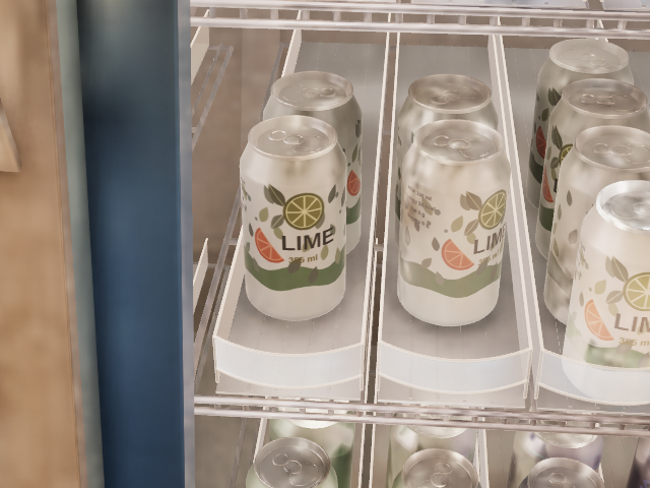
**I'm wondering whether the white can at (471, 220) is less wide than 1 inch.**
No.

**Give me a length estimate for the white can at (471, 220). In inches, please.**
Probably 5.1 inches.

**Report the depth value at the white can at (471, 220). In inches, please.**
It's about 25.8 inches away.

